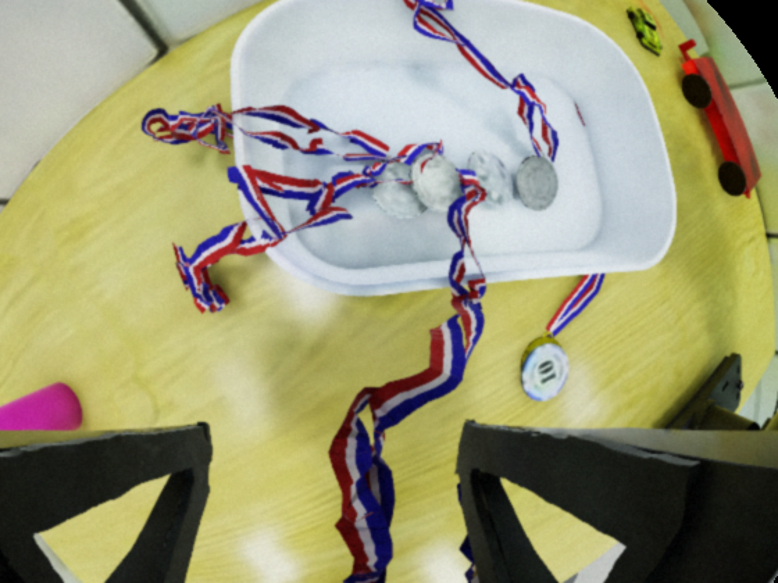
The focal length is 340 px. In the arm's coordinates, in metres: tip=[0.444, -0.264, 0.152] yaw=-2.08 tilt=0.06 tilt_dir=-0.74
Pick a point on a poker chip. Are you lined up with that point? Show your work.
Poker chip: pixel (553, 371)
Spot straight below the gripper: (334, 351)
Offset right in the image: about 0.147 m
Offset up in the image: about -0.014 m
Image right, in the arm's axes = (cos(yaw), sin(yaw)) = (cos(-2.08), sin(-2.08)) = (-0.487, -0.873)
Image up, in the arm's axes = (-sin(yaw), cos(yaw)) = (0.873, -0.487)
Move = offset right * image right + offset up * image up = 0.147 * (-0.487, -0.873) + (-0.014) * (0.873, -0.487) = (-0.084, -0.122) m
New position = tip + move = (0.444, -0.264) + (-0.084, -0.122) = (0.360, -0.386) m
Length of the move = sqrt((-0.084)^2 + (-0.122)^2) = 0.148 m
Lined up (within 0.02 m)? 0.148 >= 0.02, so no
